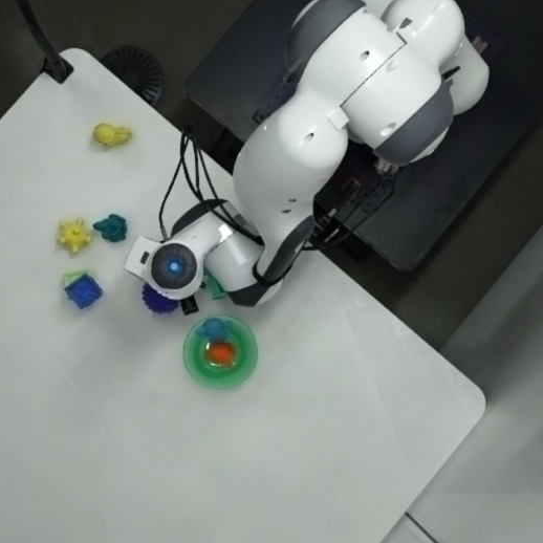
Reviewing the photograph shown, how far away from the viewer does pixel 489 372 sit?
1770 millimetres

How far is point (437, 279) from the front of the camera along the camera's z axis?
7.372ft

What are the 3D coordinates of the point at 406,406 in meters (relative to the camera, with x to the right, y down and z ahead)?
(0.294, 0.294, 1.597)

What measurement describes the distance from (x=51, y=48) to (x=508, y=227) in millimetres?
1465

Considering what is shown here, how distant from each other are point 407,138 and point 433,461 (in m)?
0.98

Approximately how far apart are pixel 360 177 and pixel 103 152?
0.55 m

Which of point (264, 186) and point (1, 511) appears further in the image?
point (1, 511)

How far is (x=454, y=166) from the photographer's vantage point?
1.52 m

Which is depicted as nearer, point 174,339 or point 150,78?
point 174,339

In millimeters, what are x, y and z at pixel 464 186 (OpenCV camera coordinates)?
(399, -176, 1522)

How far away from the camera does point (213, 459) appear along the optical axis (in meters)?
1.55

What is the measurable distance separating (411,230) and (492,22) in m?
0.47

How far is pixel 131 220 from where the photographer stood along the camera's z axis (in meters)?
1.57

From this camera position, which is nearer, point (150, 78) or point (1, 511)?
point (1, 511)

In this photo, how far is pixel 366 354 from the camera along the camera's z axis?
159.6 centimetres

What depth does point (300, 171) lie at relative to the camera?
0.85 meters

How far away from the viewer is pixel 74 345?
154.4 cm
